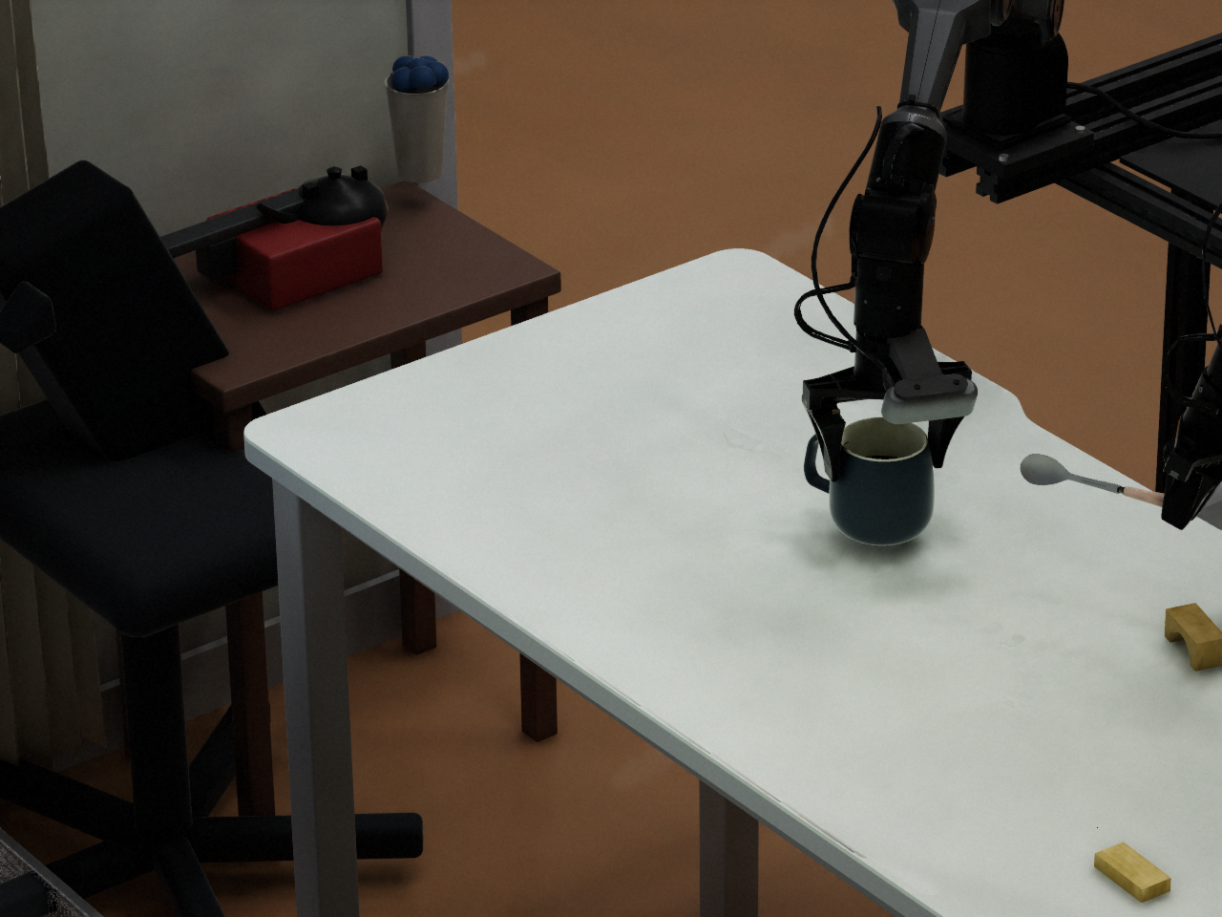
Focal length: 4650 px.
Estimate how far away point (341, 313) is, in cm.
476.7
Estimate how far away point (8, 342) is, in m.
4.453
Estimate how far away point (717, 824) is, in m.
4.738
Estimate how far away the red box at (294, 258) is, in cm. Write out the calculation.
Physical size ≈ 16.7 cm
Endpoints: (228, 282), (380, 229)
Size in pixels = √((380 − 228)² + (282 − 229)²) = 161 px
Depth = focal length × physical size / size in pixels = 4650 × 16.7 / 161 = 482.3 cm
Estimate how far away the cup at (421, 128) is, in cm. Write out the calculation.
Physical size ≈ 5.7 cm
Endpoints: (391, 127), (444, 130)
Size in pixels = √((444 − 391)² + (130 − 127)²) = 53 px
Depth = focal length × physical size / size in pixels = 4650 × 5.7 / 53 = 500.1 cm
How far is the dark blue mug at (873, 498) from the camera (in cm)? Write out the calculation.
Physical size ≈ 11.2 cm
Endpoints: (860, 419), (881, 545)
Size in pixels = √((881 − 860)² + (545 − 419)²) = 128 px
Depth = focal length × physical size / size in pixels = 4650 × 11.2 / 128 = 406.9 cm
